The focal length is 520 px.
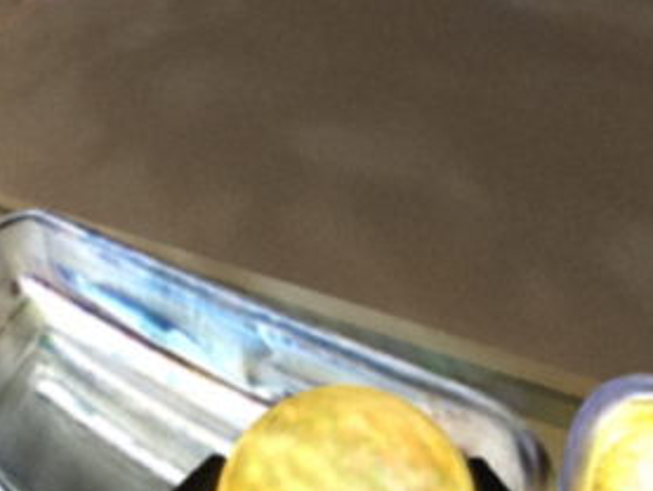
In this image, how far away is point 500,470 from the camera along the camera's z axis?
14.8 centimetres

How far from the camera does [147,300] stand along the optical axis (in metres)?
0.21

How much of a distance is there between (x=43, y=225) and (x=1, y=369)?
0.255 ft

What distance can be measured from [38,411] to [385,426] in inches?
7.78

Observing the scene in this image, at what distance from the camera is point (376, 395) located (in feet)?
0.31

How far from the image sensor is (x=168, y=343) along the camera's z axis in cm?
21.5

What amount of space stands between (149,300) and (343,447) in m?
0.15

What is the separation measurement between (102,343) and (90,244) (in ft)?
0.16

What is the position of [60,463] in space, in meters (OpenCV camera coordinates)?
(-0.119, 0.090, 0.191)

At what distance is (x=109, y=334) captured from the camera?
9.21 inches

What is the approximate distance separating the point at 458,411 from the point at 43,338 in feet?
0.69

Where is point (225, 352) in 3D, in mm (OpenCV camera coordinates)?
(-41, 42, 199)

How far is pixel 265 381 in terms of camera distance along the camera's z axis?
193 millimetres

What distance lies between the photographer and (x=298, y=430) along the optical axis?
0.09 metres

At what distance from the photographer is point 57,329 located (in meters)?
0.24

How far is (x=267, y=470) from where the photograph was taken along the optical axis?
0.08m

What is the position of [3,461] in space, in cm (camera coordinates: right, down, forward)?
(-15.3, 9.3, 19.2)
